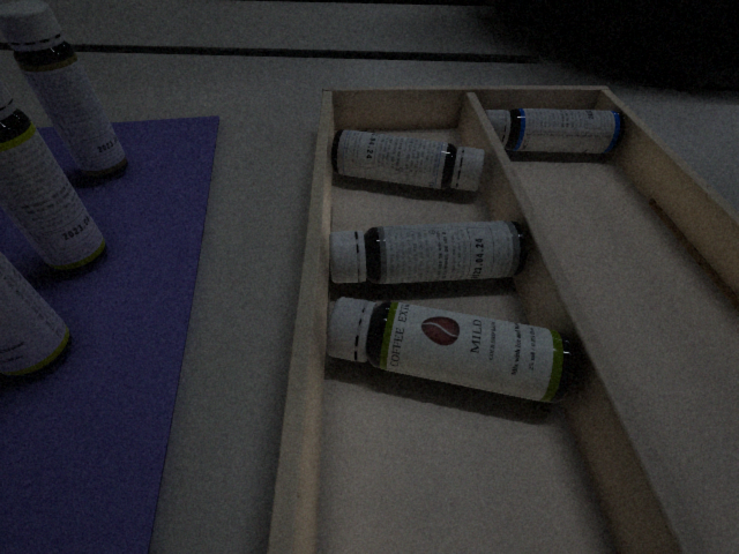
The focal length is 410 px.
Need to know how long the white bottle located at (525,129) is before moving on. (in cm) 6.4 cm
